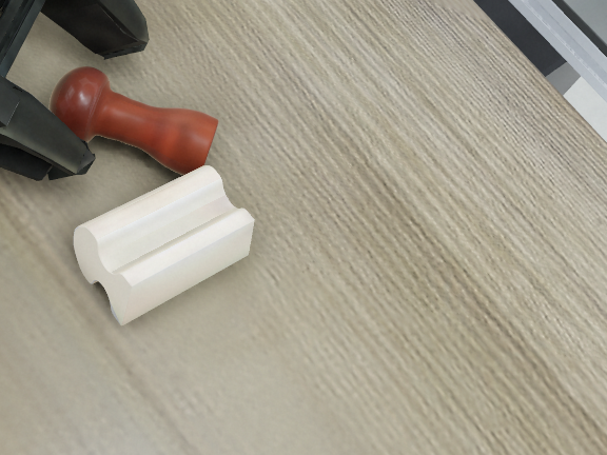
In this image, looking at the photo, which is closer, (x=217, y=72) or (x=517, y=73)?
(x=217, y=72)

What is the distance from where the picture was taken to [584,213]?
33.2cm

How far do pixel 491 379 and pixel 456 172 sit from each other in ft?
0.292

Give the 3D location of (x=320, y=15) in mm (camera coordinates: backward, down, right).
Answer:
(-344, -95, 8)

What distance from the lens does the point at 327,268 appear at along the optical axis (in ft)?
0.957

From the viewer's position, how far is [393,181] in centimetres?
31.6

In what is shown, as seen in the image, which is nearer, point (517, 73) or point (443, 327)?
point (443, 327)

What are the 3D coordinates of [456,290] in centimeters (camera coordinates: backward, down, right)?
(-30.1, 2.5, 6.0)

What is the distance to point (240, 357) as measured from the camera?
0.269 m

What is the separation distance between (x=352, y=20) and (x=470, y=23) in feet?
0.197

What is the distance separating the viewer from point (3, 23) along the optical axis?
0.791 ft

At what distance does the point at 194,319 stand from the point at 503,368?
118 mm

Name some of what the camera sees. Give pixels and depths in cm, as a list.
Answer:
- grooved wooden block [190,224]: 25.9 cm

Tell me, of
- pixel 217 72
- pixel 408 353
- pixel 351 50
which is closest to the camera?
pixel 408 353

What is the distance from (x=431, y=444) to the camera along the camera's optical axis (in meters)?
0.272

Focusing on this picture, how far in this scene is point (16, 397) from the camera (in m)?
0.247

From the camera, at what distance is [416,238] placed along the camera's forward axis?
1.006ft

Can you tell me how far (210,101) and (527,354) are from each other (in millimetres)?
160
